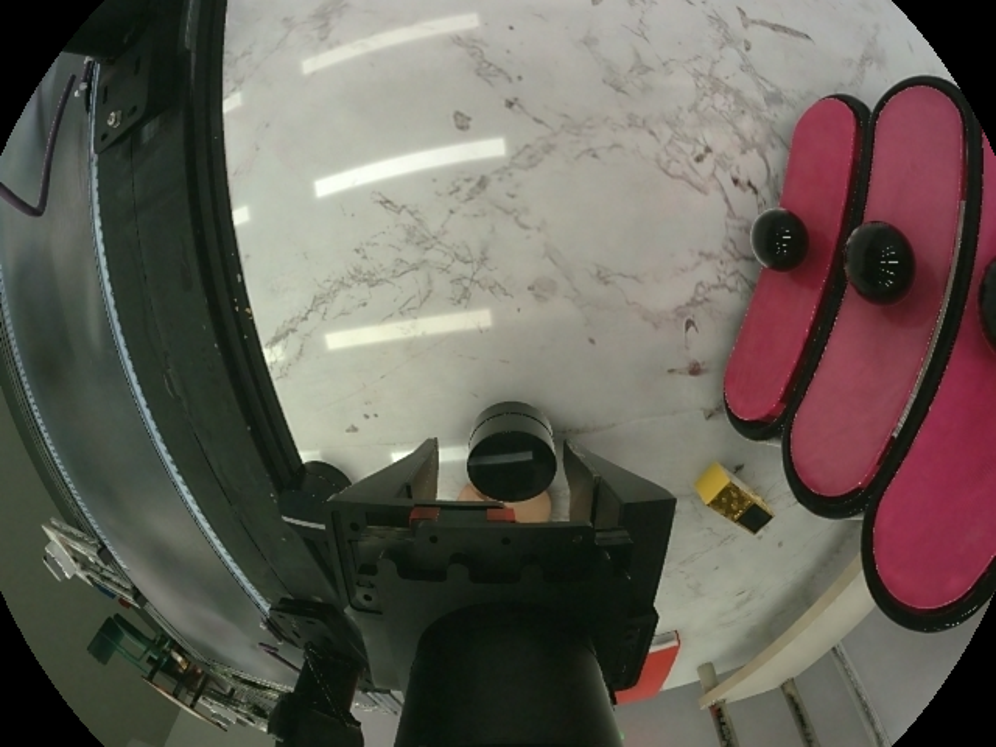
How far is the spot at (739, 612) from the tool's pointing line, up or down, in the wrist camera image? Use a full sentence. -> The tool-frame vertical offset from the gripper line to the spot at (739, 612) comes out to 23.6 cm down.
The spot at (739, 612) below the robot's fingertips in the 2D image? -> Yes.
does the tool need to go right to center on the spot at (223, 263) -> No.
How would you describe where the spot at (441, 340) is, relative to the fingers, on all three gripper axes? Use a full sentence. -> Along the gripper's own axes, the spot at (441, 340) is offset from the fingertips by 3.2 cm to the left, 6.3 cm up and 0.7 cm forward.
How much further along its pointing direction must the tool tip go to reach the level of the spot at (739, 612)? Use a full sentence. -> The forward distance from the fingertips along the gripper's axis to the spot at (739, 612) is 8.7 cm.
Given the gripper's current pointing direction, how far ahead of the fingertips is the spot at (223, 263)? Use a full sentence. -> Along where the gripper points, the separation between its tips and the spot at (223, 263) is 0.6 cm.
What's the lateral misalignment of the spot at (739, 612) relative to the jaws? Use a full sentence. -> The left/right gap between the gripper fingers and the spot at (739, 612) measures 27.3 cm to the right.
